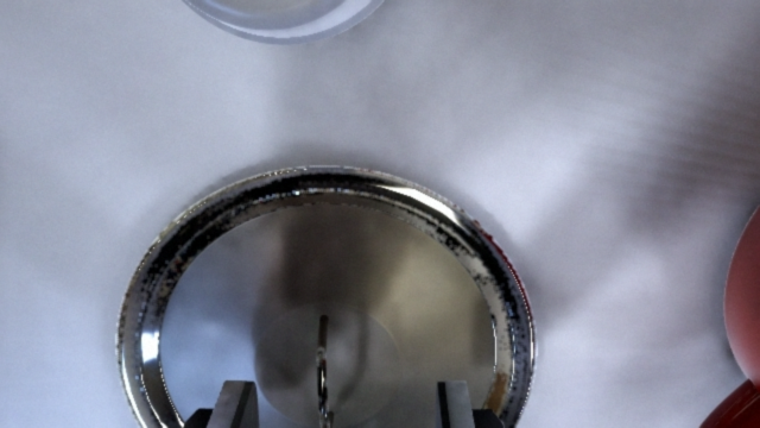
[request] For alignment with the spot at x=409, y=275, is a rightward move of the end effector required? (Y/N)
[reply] Y
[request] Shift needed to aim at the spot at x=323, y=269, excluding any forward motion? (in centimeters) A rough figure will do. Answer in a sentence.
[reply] You point straight at the spot at x=323, y=269 after moving 0 cm left and 3 cm up.
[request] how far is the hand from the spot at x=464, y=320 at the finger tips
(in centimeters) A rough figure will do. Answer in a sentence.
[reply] The Euclidean distance from the gripper fingertips to the spot at x=464, y=320 is 3 cm.
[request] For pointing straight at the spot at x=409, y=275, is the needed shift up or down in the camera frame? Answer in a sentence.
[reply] To point straight at the spot at x=409, y=275, the robot's hand shifts in its camera picture up.
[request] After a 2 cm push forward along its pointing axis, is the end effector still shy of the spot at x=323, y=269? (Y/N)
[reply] N
